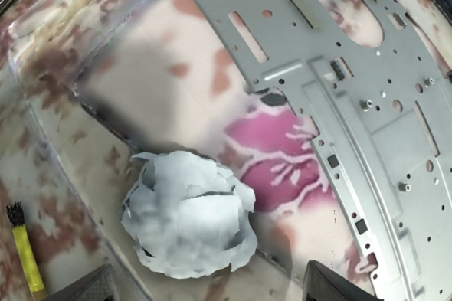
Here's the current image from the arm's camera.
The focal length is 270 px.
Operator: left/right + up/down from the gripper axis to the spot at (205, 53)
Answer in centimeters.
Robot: Move the gripper 0.1 cm to the left and 7.9 cm up.
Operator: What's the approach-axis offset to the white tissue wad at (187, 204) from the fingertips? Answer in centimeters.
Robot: About 0.6 cm.
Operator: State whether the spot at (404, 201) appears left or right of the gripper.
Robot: Should be right.
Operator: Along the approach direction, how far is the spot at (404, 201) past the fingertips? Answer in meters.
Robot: 0.027 m.
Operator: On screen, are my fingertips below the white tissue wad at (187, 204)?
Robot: Yes.
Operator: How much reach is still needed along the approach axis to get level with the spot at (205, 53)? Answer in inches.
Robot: The spot at (205, 53) is 2.4 in ahead.
